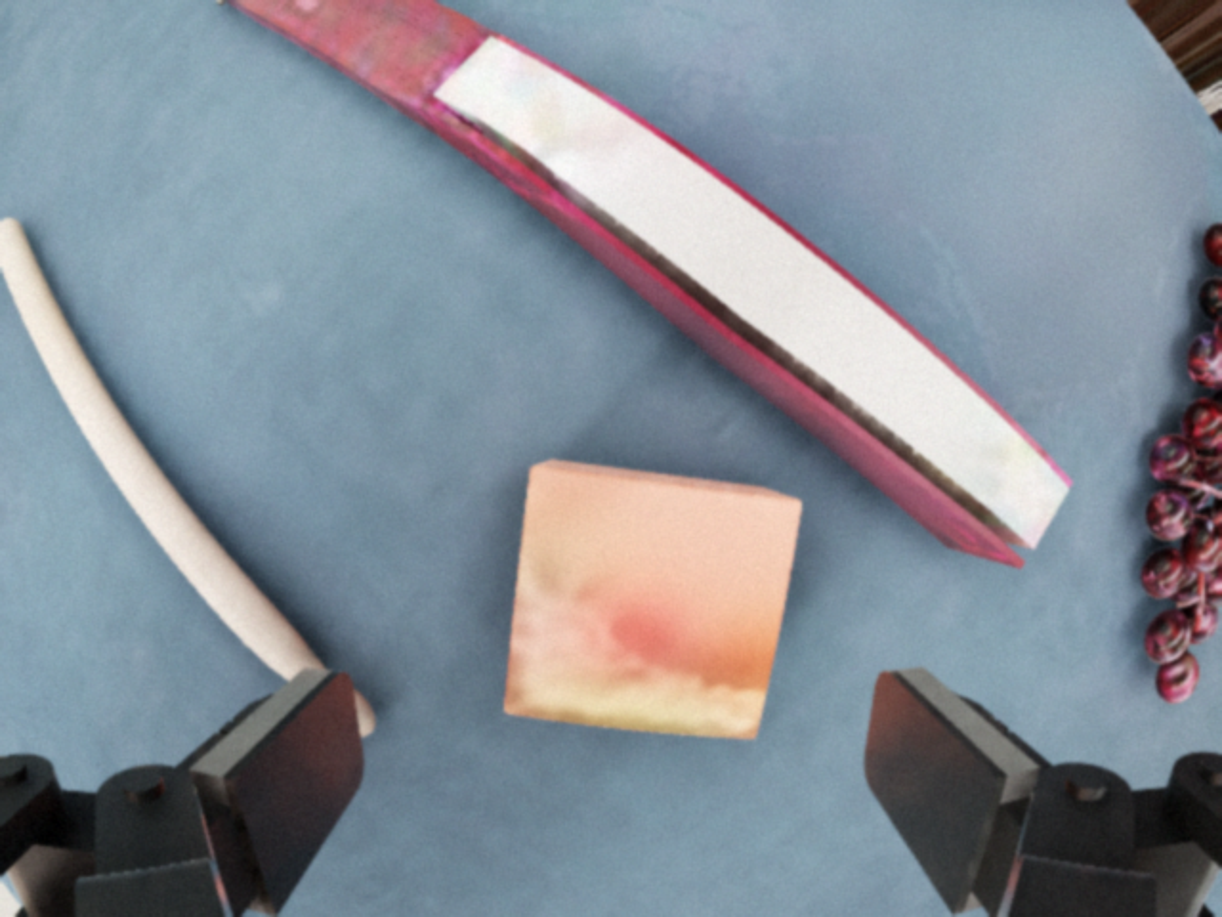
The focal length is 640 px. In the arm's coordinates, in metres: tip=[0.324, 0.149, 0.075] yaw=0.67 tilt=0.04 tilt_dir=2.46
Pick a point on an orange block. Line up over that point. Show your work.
Orange block: pixel (688, 558)
Going straight down, the gripper lands at: (614, 656)
Gap right in the picture ≈ 0.015 m
Gap up in the picture ≈ 0.021 m
Picture right, in the arm's axes = (cos(yaw), sin(yaw)) = (cos(0.67), sin(0.67)) = (0.784, 0.621)
Picture up, in the arm's axes = (-sin(yaw), cos(yaw)) = (-0.621, 0.784)
Move = gap right × picture right + gap up × picture up = 0.015 × (0.784, 0.621) + 0.021 × (-0.621, 0.784) = (-0.001, 0.026) m
Goal = tip + move = (0.324, 0.149) + (-0.001, 0.026) = (0.323, 0.175) m
Length of the move = √((-0.001)² + 0.026²) = 0.026 m
Lined up to begin with (within 0.02 m)? 0.026 ≥ 0.02, so no
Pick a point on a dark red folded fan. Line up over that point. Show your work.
Dark red folded fan: pixel (697, 241)
Going straight down, the gripper lands at: (614, 656)
Gap right in the picture ≈ 0.020 m
Gap up in the picture ≈ 0.091 m
Picture right, in the arm's axes = (cos(yaw), sin(yaw)) = (cos(0.67), sin(0.67)) = (0.784, 0.621)
Picture up, in the arm's axes = (-sin(yaw), cos(yaw)) = (-0.621, 0.784)
Move = gap right × picture right + gap up × picture up = 0.020 × (0.784, 0.621) + 0.091 × (-0.621, 0.784) = (-0.041, 0.084) m
Goal = tip + move = (0.324, 0.149) + (-0.041, 0.084) = (0.283, 0.233) m
Length of the move = √((-0.041)² + 0.084²) = 0.093 m
Lined up to begin with (within 0.02 m)? 0.093 ≥ 0.02, so no
